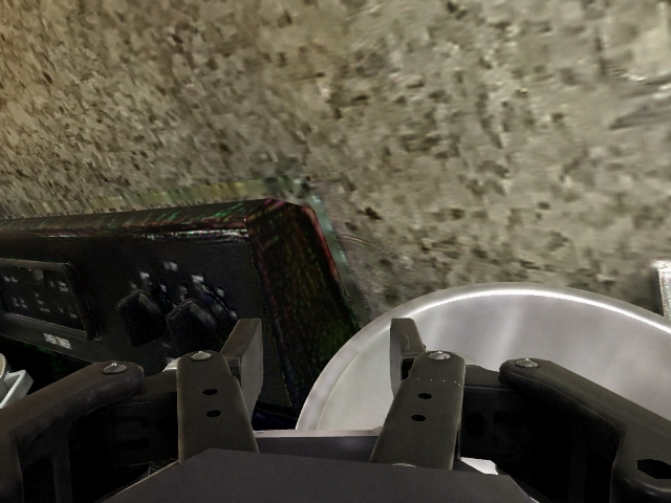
The depth of the burner knob at pixel x=193, y=330 is 42.3 cm.
The depth of the point at x=99, y=488 is 12.4 cm.
The depth of the point at x=521, y=359 is 13.4 cm.
The depth of the point at x=406, y=342 is 15.3 cm.
The depth of the point at x=346, y=347 is 23.9 cm.
The depth of the point at x=586, y=344 is 27.5 cm.
